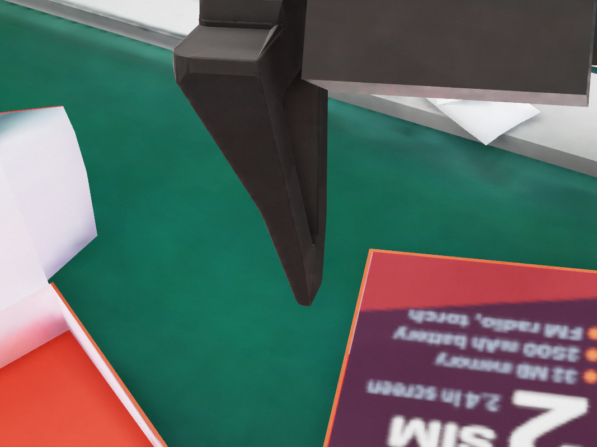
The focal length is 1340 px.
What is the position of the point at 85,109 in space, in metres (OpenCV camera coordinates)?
(-0.087, -0.047, 0.548)

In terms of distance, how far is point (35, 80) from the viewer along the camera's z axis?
56.4 cm

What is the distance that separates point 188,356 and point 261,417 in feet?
0.122

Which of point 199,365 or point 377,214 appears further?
point 377,214

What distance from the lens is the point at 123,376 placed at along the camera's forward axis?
459mm

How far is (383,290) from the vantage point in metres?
0.403

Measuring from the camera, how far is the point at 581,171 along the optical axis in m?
0.495

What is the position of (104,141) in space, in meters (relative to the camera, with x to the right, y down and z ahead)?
(-0.078, -0.033, 0.535)

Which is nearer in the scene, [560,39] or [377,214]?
[560,39]

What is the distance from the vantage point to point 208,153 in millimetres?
524

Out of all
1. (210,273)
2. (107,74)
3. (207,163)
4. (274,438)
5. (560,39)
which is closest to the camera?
(560,39)

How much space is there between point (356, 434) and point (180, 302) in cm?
12.5

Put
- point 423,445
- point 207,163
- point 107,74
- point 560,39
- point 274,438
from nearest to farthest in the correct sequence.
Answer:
point 560,39 < point 423,445 < point 274,438 < point 207,163 < point 107,74

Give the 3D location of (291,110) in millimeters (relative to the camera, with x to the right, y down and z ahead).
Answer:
(-2, -28, 331)

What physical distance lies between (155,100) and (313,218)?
23.0cm

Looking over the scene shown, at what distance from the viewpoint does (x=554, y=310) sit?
39.1 centimetres

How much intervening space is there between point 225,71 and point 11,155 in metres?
0.116

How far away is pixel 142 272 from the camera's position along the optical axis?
48.8 cm

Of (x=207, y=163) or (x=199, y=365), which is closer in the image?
(x=199, y=365)

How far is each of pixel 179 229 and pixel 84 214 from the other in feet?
0.305

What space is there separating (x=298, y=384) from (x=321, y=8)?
10.35 inches

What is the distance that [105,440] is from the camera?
1.316 ft

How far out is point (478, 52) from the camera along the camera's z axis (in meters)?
0.195
